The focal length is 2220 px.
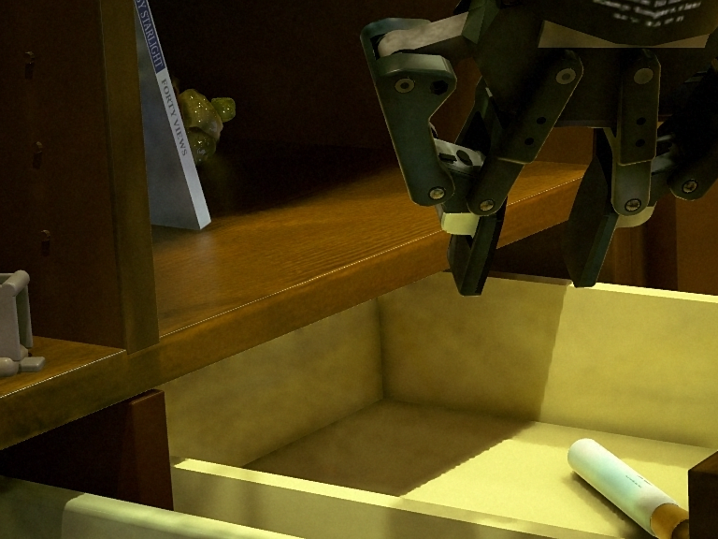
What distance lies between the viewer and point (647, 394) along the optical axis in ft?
3.418

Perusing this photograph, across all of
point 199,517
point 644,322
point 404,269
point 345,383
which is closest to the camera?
point 199,517

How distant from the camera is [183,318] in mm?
822

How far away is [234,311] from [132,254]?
0.064 m

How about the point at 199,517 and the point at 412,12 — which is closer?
the point at 199,517

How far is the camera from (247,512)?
2.656 ft

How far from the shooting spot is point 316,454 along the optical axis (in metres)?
1.053

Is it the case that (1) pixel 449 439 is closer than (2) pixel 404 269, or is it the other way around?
(2) pixel 404 269

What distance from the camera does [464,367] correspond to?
1100mm

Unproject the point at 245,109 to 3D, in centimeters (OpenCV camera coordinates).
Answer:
(-6.1, -8.5, 118.3)

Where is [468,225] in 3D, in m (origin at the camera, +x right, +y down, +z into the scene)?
(0.035, -0.014, 0.713)

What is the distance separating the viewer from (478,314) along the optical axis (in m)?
1.088

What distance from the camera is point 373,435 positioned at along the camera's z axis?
3.529 ft

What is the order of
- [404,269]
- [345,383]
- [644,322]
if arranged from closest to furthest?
[404,269] < [644,322] < [345,383]

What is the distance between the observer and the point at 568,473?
3.299 feet

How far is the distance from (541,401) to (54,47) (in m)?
0.390

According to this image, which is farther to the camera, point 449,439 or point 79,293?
point 449,439

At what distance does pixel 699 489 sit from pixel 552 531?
3.17 inches

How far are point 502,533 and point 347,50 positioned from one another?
1.452ft

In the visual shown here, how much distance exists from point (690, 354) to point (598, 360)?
0.050 metres

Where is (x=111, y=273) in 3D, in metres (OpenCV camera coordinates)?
(-0.087, 0.001, 0.780)

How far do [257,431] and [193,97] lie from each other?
0.196m

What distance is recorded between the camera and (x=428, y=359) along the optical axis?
3.648 ft
